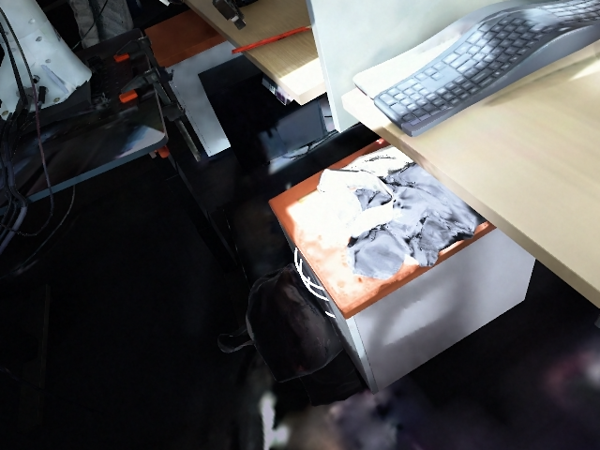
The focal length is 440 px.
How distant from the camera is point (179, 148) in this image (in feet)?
7.860

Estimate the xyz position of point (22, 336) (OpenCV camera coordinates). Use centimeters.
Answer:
(-100.8, 40.4, 159.2)

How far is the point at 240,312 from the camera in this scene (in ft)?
5.030

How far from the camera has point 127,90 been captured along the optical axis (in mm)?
981

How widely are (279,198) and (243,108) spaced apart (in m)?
0.869

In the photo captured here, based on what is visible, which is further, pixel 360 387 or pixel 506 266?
pixel 360 387

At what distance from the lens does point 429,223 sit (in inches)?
36.11

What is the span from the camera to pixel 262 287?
114.8cm

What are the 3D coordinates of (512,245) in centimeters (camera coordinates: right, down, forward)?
(52.1, 4.9, 107.3)

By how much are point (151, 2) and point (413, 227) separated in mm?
2091

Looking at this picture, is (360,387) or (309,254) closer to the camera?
(309,254)

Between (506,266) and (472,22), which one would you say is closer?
(472,22)

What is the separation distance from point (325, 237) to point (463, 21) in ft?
1.692

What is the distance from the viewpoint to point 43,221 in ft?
7.508

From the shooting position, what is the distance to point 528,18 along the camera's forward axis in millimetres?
719

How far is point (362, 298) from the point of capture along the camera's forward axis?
898 millimetres

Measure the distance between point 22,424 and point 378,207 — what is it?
139.2cm
